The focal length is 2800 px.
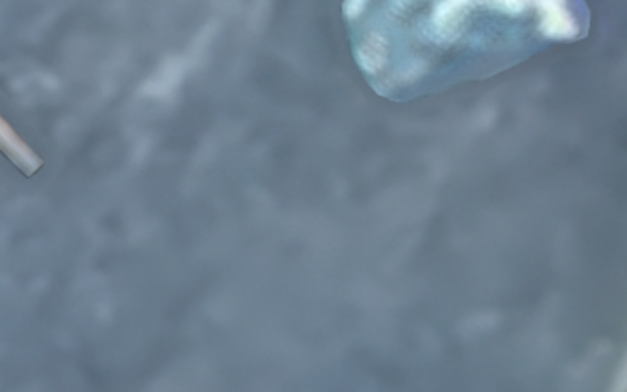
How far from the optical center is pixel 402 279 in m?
0.83

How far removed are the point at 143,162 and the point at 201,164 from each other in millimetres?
18

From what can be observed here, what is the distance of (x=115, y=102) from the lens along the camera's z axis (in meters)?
0.85

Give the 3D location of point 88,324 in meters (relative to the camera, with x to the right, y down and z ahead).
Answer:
(-0.067, 0.039, 0.838)

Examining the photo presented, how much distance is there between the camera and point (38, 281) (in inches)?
33.12

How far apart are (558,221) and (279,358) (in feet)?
0.30

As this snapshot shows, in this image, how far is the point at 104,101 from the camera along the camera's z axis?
2.791 feet

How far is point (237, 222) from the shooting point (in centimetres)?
84.1

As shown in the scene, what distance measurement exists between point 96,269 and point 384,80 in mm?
104

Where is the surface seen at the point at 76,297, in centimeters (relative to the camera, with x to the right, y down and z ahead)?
(-7.1, 3.0, 84.0)

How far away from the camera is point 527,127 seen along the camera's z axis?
835mm

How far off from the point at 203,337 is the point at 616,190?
0.13m

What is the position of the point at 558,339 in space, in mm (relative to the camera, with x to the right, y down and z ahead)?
(72, 42, 825)

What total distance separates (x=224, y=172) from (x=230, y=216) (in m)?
0.01

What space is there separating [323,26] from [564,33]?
0.07m

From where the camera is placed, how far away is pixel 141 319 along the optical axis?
2.746 feet

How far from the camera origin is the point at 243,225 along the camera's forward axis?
2.757 feet

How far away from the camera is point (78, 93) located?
2.794 feet
